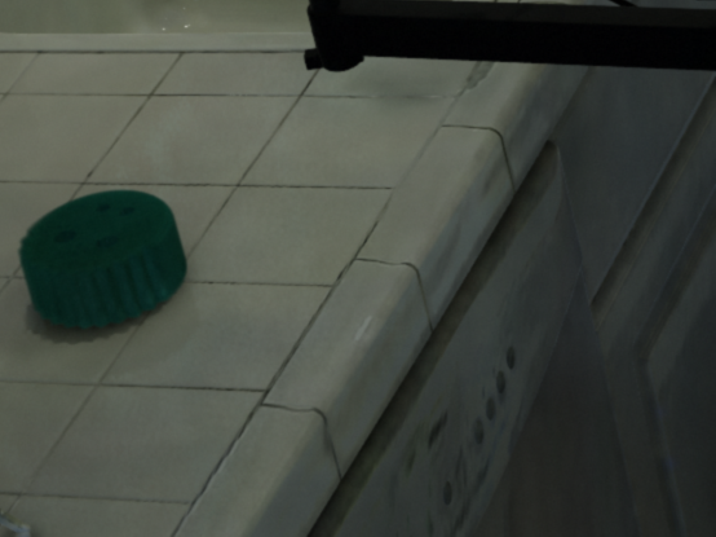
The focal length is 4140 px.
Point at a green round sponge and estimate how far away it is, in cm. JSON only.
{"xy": [123, 263], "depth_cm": 253.6}
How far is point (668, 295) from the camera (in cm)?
297.7
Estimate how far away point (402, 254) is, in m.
2.547
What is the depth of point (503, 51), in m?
2.202
